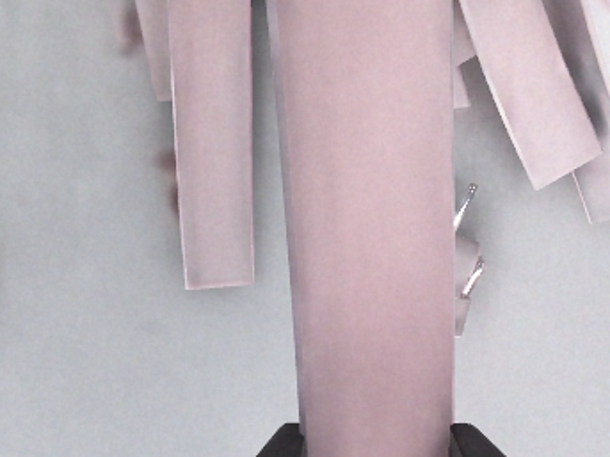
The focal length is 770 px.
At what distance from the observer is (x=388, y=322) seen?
8.6 cm

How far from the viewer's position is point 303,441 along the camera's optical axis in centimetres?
8.7

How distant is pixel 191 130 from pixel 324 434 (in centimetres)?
11.9

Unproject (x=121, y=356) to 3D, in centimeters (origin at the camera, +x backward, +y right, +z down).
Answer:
(-23.8, -5.6, 3.9)

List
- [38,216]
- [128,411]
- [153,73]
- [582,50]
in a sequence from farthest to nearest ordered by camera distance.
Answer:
[128,411] > [38,216] > [153,73] > [582,50]

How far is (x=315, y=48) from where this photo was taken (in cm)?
7.3

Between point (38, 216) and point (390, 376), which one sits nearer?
point (390, 376)

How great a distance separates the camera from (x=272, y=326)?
0.734 ft

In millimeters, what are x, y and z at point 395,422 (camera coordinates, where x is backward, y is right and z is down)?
(-90, 11, 23)

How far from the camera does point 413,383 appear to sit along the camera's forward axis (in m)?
0.09

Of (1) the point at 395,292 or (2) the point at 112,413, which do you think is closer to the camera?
(1) the point at 395,292

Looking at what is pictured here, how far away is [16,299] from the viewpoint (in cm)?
23.5

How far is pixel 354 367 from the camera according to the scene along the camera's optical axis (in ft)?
0.28

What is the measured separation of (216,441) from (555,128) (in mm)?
143

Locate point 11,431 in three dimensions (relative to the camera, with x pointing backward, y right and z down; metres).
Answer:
(-0.258, -0.097, 0.067)

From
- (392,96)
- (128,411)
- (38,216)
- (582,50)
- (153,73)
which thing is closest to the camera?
(392,96)

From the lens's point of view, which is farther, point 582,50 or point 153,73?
point 153,73

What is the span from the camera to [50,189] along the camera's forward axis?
0.22 metres

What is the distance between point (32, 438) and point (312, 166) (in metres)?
0.21

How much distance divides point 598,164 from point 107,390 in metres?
0.16

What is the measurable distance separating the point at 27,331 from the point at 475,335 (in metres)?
0.14

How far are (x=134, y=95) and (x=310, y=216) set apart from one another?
0.13 m

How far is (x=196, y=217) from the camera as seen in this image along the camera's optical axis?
20.5cm
